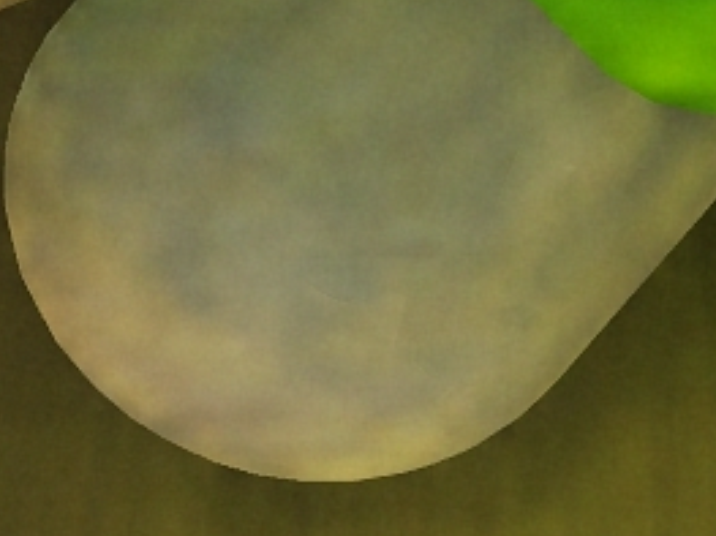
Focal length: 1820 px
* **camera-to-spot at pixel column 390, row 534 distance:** 169 millimetres
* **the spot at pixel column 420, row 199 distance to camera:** 112 millimetres
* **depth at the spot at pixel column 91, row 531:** 171 millimetres
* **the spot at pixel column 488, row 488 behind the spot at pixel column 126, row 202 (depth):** 57 millimetres
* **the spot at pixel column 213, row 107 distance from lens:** 112 millimetres
